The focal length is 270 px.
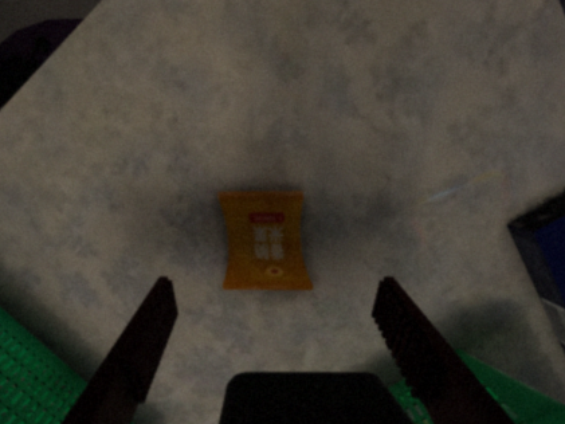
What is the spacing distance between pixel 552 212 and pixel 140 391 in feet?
0.908

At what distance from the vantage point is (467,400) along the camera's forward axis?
0.072 m

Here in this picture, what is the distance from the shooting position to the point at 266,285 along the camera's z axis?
0.209 m

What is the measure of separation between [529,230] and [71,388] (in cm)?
38.6

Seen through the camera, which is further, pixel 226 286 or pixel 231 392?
pixel 226 286

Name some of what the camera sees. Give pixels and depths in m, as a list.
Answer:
- yellow snack bag [261, 252]: 0.194 m

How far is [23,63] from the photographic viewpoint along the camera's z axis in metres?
0.516

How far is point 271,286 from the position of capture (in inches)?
8.25

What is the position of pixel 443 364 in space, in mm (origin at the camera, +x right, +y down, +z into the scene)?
(48, 48, 82)

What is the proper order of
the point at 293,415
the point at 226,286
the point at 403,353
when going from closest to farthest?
the point at 293,415
the point at 403,353
the point at 226,286

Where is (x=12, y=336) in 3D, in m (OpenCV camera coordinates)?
(-0.224, 0.104, 0.192)

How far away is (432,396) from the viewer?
0.278 feet

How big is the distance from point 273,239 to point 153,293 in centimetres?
10.0

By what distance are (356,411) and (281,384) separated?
0.010 metres

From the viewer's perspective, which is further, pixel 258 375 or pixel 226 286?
pixel 226 286

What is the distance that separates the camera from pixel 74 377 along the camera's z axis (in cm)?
21.2

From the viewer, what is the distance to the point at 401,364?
102 mm

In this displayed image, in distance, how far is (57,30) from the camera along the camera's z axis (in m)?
0.541
